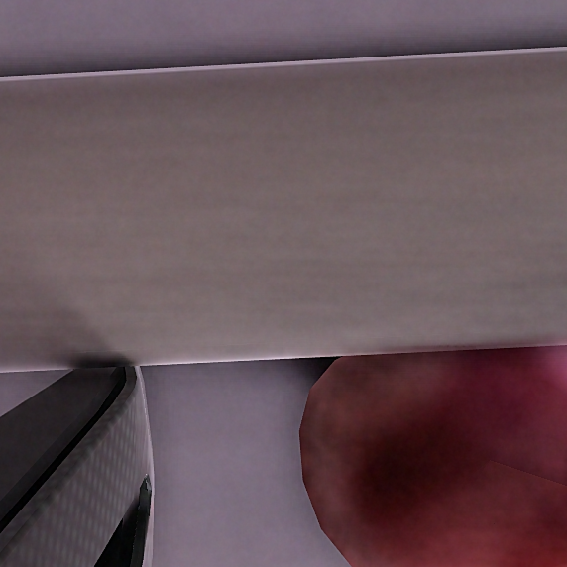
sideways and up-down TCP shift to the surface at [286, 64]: Left: 1.7 cm, up: 3.4 cm
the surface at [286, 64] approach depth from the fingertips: 0.7 cm
